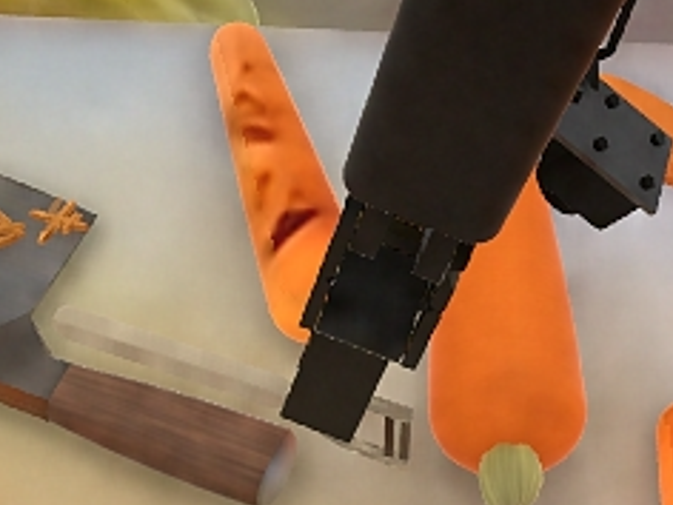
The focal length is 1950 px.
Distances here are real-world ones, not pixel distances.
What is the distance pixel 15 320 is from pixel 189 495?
0.092 meters

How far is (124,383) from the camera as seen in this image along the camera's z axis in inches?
26.75

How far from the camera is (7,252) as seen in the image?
722mm

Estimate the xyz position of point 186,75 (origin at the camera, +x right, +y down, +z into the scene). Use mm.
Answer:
(-60, -71, 785)

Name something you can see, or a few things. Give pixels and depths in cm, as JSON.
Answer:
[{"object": "pale beige utensil", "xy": [183, 355], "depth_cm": 61.4}]

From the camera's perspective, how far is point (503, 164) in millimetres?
440

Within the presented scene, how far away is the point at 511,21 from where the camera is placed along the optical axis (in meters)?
0.408

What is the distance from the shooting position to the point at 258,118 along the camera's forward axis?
0.734 meters

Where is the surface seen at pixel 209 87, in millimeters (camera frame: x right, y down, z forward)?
(-51, -66, 781)

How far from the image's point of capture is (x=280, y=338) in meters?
0.714

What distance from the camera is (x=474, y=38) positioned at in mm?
414

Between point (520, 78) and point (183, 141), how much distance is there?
1.181 feet

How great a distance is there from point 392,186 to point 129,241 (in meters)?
0.296

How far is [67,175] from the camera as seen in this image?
2.473 feet
